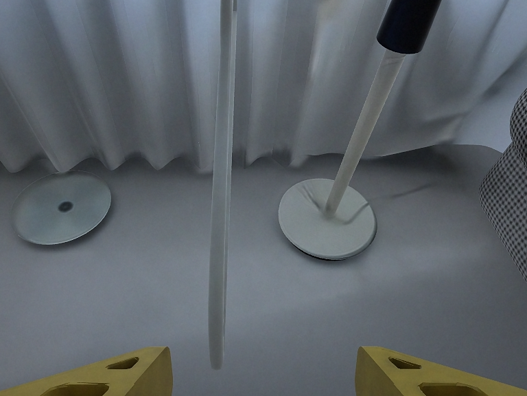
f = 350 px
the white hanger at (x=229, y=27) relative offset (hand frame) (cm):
1.9 left; 9.6 up; 13.8 forward
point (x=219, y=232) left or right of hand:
left
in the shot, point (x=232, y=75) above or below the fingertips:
above
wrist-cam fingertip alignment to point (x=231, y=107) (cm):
2.8 left; 4.6 up
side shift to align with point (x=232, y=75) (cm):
3.0 left
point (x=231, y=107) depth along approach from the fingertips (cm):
24.4
